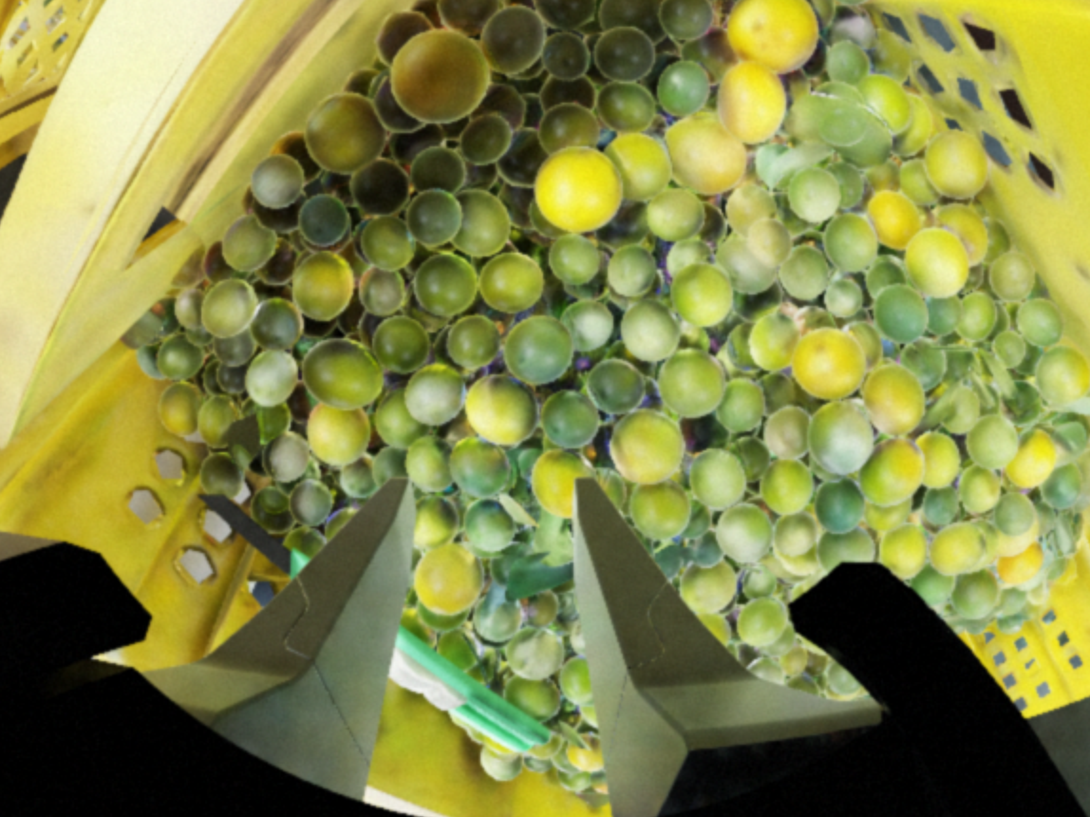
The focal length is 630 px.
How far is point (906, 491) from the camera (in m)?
0.19
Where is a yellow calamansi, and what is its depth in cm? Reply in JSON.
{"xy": [337, 432], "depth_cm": 22.1}
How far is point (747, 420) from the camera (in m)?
0.21
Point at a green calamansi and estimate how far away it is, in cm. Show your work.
Pixel: (720, 479)
Edge pixels: (717, 448), (717, 508)
Span in the image = 508 - 448 = 60 px
True span ≈ 2.1 cm
Depth = focal length × true span / span in the image = 630 × 2.1 / 60 = 22.1 cm
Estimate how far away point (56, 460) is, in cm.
19.1
